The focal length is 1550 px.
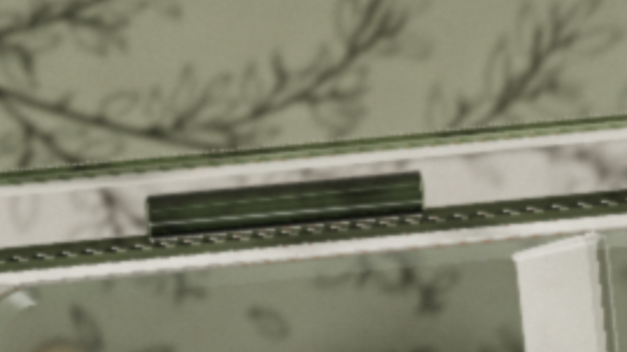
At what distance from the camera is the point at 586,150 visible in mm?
210

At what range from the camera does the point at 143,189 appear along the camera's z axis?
0.209 m

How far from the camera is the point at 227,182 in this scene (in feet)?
0.686

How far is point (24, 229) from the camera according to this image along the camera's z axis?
209 mm

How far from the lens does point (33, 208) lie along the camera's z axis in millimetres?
209

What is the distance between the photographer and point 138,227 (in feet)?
0.684

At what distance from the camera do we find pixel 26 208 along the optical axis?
0.685 ft

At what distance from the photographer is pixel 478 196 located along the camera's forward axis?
0.686 feet
